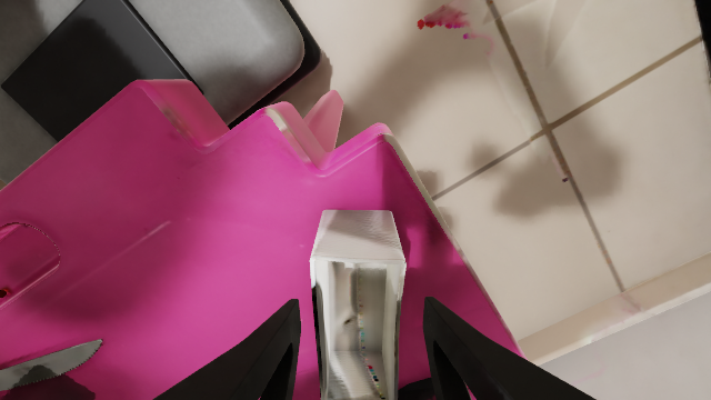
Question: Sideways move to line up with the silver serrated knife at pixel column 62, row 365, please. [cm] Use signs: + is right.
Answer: -16.7

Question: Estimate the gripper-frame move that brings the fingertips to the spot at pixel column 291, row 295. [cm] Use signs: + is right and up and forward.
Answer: -3.5, -2.5, +4.1

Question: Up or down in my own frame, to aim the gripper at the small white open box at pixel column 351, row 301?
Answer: down

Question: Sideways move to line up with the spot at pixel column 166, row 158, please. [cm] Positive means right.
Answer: -8.4

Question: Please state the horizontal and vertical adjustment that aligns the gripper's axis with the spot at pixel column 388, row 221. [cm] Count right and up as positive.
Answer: +1.2, +2.3

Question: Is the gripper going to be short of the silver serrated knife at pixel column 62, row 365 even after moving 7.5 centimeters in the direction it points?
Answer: no

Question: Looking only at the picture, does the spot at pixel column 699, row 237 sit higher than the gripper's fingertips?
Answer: yes

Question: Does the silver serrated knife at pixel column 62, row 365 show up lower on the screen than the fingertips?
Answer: yes

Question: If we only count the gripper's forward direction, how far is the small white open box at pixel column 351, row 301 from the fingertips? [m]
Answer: 0.037

